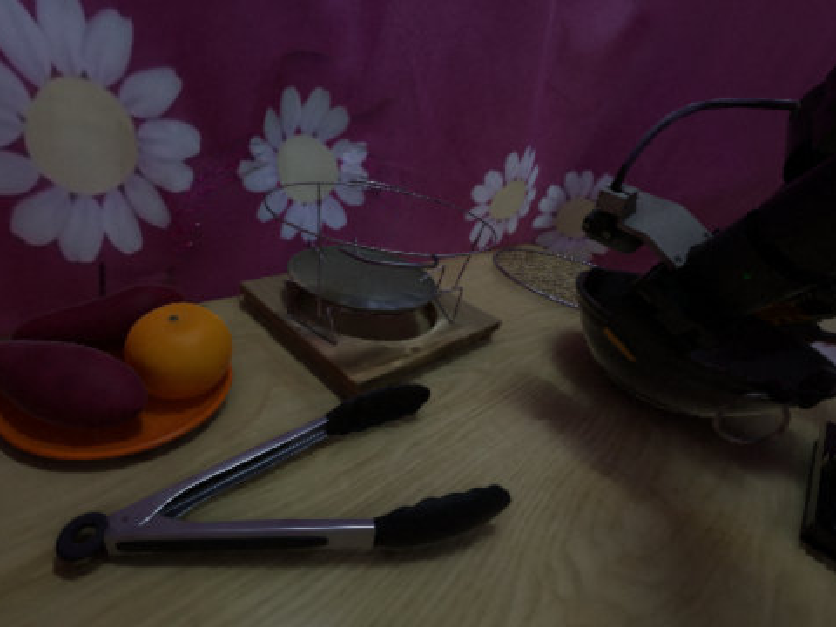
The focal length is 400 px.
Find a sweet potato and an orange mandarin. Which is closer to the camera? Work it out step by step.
Sweet potato: pixel (77, 401), depth ≈ 24.8 cm
Orange mandarin: pixel (194, 345), depth ≈ 29.1 cm
Comparison: 24.8 < 29.1
Closer: sweet potato
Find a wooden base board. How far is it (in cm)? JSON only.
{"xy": [368, 361], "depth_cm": 36.1}
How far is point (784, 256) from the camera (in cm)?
24.0
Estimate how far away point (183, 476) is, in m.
0.260
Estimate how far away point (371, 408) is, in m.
0.320
